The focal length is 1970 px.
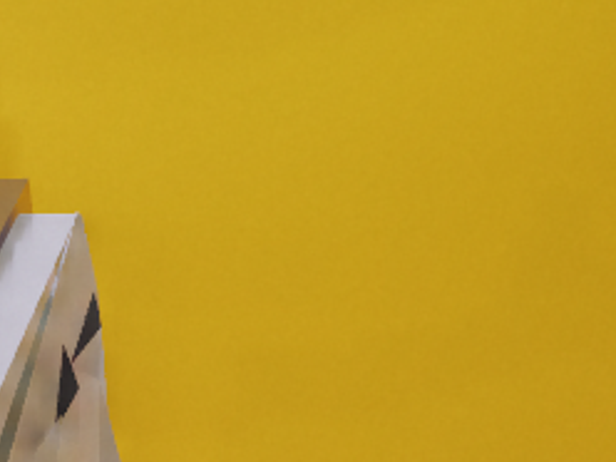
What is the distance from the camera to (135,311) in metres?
0.159

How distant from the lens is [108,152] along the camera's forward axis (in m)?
0.166

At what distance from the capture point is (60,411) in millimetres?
61

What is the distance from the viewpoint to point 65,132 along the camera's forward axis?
0.550 ft

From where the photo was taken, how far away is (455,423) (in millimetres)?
153

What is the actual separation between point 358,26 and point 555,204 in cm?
2.4

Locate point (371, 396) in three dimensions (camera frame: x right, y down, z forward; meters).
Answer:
(0.005, 0.013, 0.155)

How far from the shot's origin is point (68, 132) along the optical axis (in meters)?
0.168

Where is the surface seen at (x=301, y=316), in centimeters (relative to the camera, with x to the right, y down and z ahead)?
(0.0, 0.7, 15.8)

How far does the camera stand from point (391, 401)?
0.154 meters

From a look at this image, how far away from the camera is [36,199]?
16.5 cm

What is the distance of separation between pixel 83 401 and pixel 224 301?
0.093m

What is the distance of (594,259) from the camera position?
159mm

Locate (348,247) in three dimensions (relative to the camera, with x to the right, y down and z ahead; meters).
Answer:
(0.003, 0.001, 0.161)
